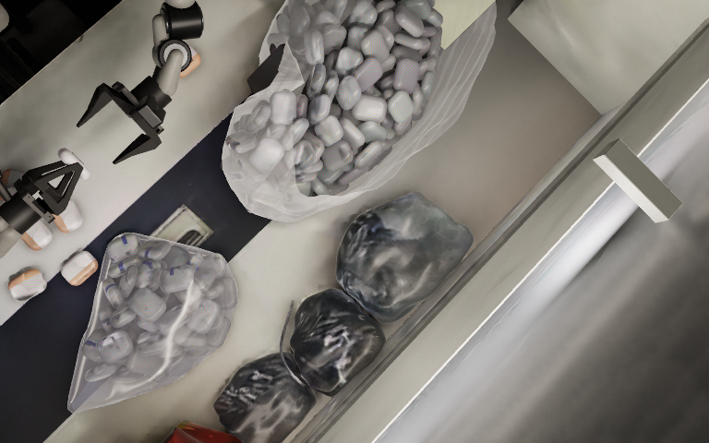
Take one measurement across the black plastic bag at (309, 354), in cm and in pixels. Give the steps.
Actual span ~ 30.6 cm
Edges: (232, 434), (357, 305)
Span in pixels = sqrt((357 - 232)**2 + (434 - 305)**2) = 180 px
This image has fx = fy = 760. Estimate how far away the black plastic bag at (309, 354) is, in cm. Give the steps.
Distance from the camera = focal length * actual span / span in pixels = 760 * 30.6 / 180 = 129.2 cm
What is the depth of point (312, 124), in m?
1.358
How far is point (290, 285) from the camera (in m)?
1.435
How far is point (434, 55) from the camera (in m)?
1.417
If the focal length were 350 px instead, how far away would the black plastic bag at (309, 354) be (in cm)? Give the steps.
Distance from the camera = focal length * actual span / span in pixels = 350 * 30.6 / 180 = 59.5 cm
